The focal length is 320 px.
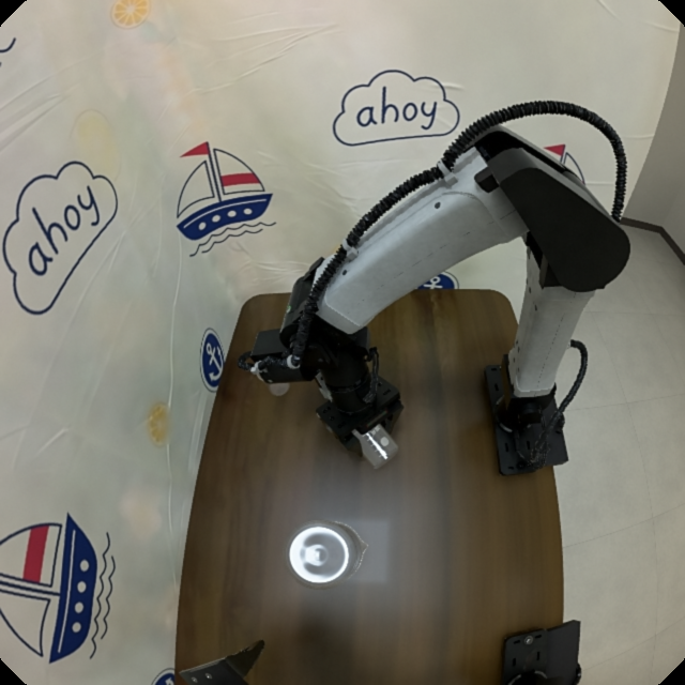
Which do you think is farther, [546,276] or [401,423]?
[401,423]

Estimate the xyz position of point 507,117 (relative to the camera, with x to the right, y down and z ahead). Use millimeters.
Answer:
(104, -141, 148)

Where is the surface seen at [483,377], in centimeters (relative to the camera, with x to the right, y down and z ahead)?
(25.9, 6.4, 55.1)

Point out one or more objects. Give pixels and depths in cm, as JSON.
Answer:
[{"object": "large clear glass beaker", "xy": [305, 557], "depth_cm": 30.6}]

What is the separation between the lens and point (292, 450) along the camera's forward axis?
51.0cm

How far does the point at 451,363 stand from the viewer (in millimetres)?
576

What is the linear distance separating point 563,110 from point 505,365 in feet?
1.04

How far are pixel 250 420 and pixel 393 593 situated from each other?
376mm

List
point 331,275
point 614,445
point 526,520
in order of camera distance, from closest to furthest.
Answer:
point 331,275
point 526,520
point 614,445

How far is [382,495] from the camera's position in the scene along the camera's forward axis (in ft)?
1.48

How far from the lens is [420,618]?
1.083ft

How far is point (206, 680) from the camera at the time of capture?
0.12 metres

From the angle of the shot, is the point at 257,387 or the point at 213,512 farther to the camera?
the point at 257,387

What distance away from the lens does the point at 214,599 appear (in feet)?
1.19

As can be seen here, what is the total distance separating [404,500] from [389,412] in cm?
15.3

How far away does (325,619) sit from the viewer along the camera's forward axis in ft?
1.12

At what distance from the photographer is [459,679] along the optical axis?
10.07 inches

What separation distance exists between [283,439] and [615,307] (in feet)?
6.88
